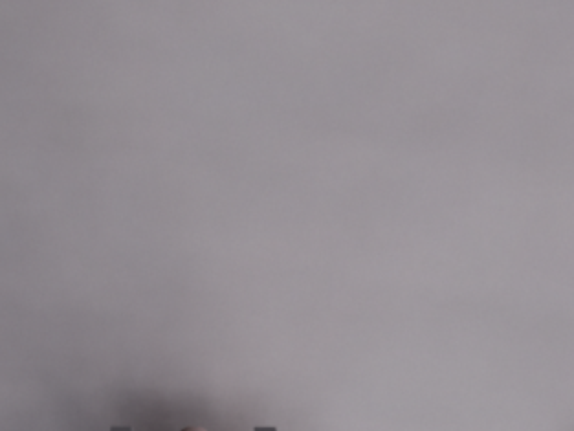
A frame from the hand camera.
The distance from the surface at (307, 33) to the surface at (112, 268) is 4.6 cm.
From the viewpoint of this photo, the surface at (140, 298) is 11.9 cm away.
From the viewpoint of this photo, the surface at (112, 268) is 11.5 cm away.
